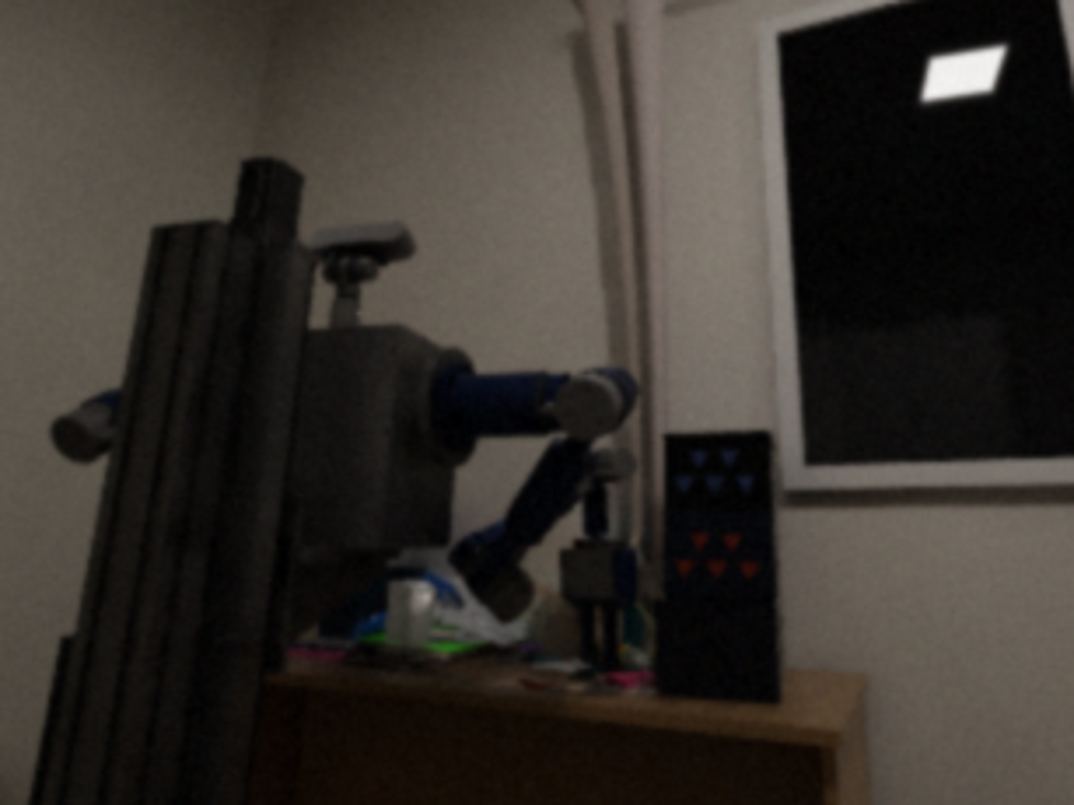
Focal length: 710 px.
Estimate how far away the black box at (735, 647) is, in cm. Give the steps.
Actual span ≈ 17.0 cm
Opposite edges: (655, 647), (780, 647)
Apparent span = 780 - 655 = 125 px
Depth = focal length · actual span / apparent span = 710 · 17.0 / 125 = 96.6 cm
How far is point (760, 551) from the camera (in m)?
1.06
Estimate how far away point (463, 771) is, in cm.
137.7
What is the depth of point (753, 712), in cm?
90.0
